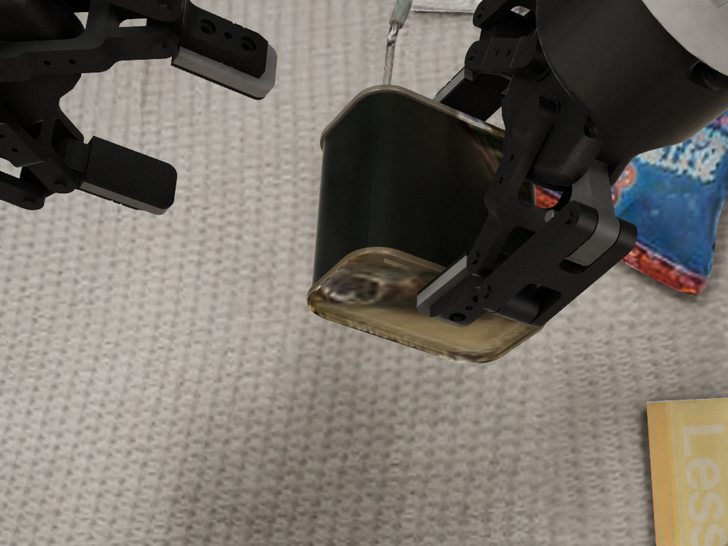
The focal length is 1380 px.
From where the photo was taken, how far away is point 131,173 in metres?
0.554

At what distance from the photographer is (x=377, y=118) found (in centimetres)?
55.2

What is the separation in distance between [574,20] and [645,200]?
0.307 meters

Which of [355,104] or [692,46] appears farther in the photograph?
[355,104]

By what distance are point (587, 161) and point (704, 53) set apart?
0.211 ft

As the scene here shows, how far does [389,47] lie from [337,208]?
0.566 feet

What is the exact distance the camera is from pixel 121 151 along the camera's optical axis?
556 millimetres

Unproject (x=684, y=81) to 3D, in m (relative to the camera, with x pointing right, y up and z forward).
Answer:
(0.101, 0.060, 0.433)

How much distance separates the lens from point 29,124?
0.528m

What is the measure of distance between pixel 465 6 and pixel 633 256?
0.220 metres

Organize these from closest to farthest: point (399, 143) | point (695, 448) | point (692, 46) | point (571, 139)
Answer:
point (692, 46)
point (571, 139)
point (399, 143)
point (695, 448)

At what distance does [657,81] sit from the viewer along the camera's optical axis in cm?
43.6

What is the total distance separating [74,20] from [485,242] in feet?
0.546

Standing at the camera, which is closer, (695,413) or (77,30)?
(77,30)

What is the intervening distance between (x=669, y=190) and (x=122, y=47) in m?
0.364

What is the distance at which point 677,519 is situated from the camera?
0.657m

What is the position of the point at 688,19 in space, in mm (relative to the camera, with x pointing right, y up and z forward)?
(97, 75, 410)

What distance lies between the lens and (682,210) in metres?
0.735

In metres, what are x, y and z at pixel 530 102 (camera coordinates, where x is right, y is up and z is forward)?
(0.059, 0.060, 0.485)

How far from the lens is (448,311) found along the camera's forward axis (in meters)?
0.522

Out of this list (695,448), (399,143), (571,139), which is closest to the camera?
(571,139)

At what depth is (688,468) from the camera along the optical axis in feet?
2.195
